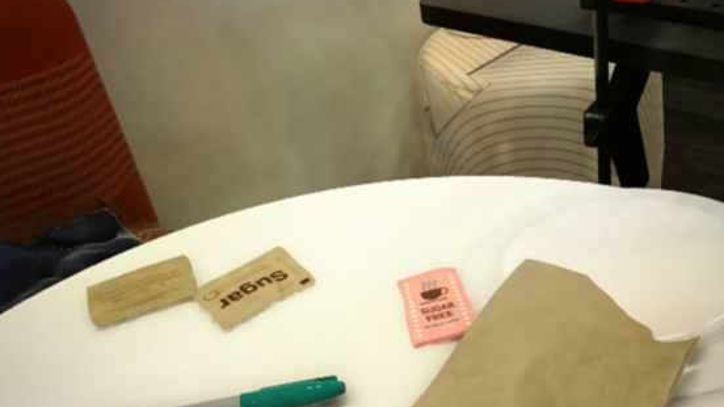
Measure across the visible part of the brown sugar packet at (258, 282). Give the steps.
True size: about 6.1 cm
Edges: (207, 310), (297, 262)
Size in pixels = sqrt((297 - 207)^2 + (310 - 262)^2) = 102 px
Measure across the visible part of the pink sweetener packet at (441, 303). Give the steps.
True size: about 3.6 cm
Edges: (405, 314), (468, 296)
Size in pixels = sqrt((468 - 405)^2 + (314 - 296)^2) = 66 px
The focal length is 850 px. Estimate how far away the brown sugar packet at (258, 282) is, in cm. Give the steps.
Depth = focal length * true size / size in pixels = 850 * 6.1 / 102 = 50.8 cm
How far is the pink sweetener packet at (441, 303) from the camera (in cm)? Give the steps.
Depth = focal length * true size / size in pixels = 850 * 3.6 / 66 = 46.4 cm
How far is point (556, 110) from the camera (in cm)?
139.2
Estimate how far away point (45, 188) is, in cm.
109.3
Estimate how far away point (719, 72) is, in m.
0.568
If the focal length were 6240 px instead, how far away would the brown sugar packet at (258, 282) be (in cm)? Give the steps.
Depth = focal length * true size / size in pixels = 6240 * 6.1 / 102 = 373.2 cm
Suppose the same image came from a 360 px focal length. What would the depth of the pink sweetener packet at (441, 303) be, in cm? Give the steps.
Depth = focal length * true size / size in pixels = 360 * 3.6 / 66 = 19.6 cm
